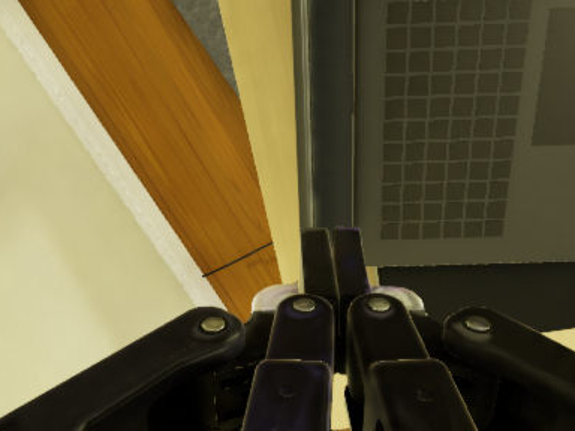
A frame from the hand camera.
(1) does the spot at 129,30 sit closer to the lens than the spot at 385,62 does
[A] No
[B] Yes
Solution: A
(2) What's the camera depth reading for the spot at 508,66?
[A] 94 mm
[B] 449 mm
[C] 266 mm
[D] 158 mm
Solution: B
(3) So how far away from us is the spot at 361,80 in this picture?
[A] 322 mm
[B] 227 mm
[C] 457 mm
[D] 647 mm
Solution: C
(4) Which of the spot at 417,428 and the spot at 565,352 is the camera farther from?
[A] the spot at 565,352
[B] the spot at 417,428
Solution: A
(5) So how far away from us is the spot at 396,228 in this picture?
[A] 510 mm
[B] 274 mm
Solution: A
